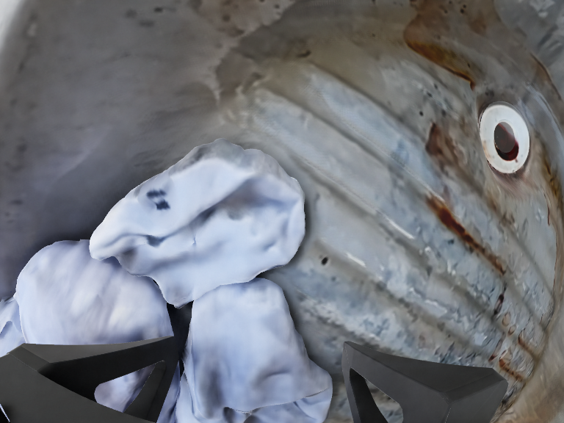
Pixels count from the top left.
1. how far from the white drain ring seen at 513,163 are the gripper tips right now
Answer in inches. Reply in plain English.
Approximately 10 inches.
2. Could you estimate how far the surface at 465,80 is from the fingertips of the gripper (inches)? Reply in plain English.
Looks like 9 inches.
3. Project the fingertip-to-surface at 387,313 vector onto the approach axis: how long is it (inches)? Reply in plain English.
Looks like 1 inch.
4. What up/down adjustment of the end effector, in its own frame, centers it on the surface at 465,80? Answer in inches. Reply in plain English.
The TCP, moving up or down in the gripper's own frame to center on the surface at 465,80, needs to go 6 inches up.
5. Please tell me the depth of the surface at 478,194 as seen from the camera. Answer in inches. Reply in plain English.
About 5 inches.
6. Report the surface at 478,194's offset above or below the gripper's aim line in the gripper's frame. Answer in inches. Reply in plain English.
3 inches up in the tool frame.
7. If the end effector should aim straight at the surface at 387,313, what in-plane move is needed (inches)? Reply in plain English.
The offset is 3 inches right and 0 inches up.
